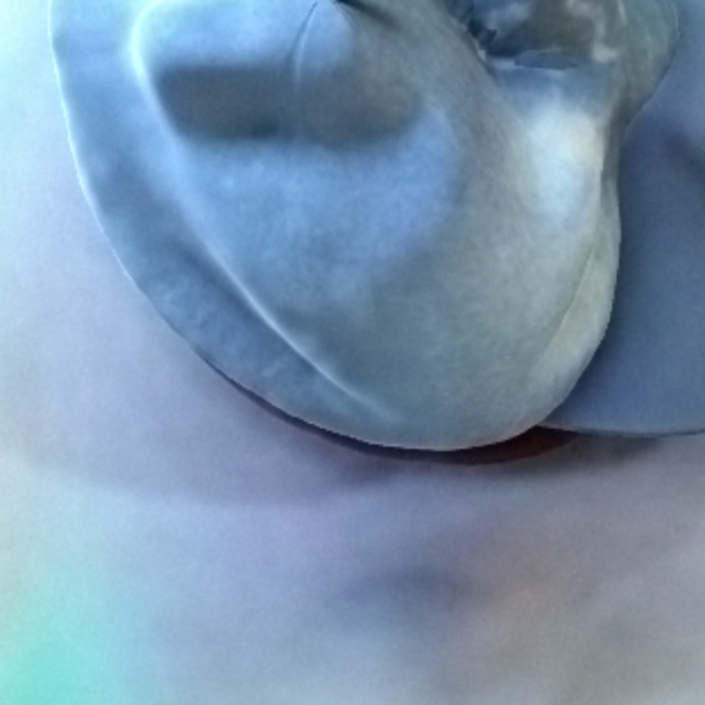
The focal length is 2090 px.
Estimate how far from the lens pixel column 245, row 635 is. Answer in metres. Format: JSON
=> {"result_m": 0.667}
the camera and the light blue cap seen at column 649, row 132 less than 0.4 m apart? Format: JSON
=> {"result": false}
How far does the camera sit from pixel column 28, row 245? Answer in metres. Format: JSON
=> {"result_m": 0.703}
For this image, determine the depth of pixel column 87, row 153. Answer in metres. Format: JSON
=> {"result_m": 0.618}
Kindly provide the distance between the light blue cap seen at column 649, row 132 and pixel column 694, row 334. Answer in metres. Format: JSON
=> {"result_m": 0.060}
Now find how far pixel column 87, row 153 is from pixel column 28, row 245. Answer in metres. Format: JSON
=> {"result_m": 0.093}
what depth is pixel column 359, row 524 at
Answer in metres. Format: JSON
=> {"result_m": 0.667}
what is distance of pixel column 357, row 517 to the camera
Answer in metres. Format: JSON
=> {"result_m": 0.668}
